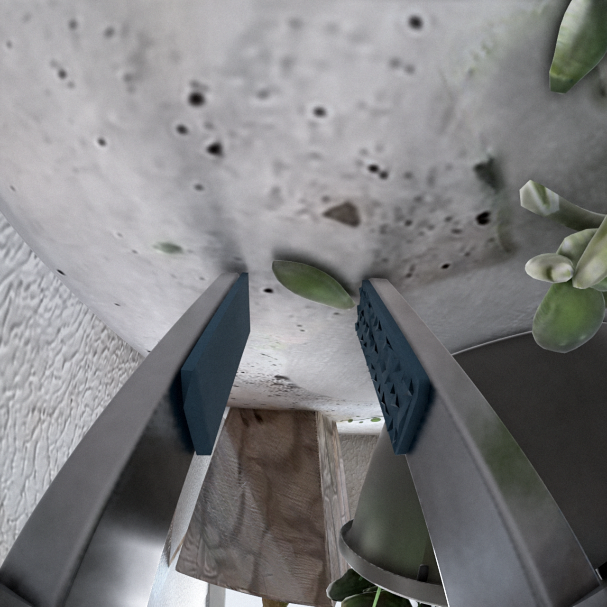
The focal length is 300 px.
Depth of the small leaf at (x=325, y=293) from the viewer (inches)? Looks like 3.5in.
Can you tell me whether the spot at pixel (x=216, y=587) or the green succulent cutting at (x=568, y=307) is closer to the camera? The closer one is the green succulent cutting at (x=568, y=307).
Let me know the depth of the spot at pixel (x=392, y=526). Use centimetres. Maybe 11.0cm.
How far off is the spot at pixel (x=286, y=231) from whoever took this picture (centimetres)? I'd say 7.5cm.
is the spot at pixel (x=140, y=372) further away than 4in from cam nope
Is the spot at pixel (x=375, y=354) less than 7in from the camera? yep
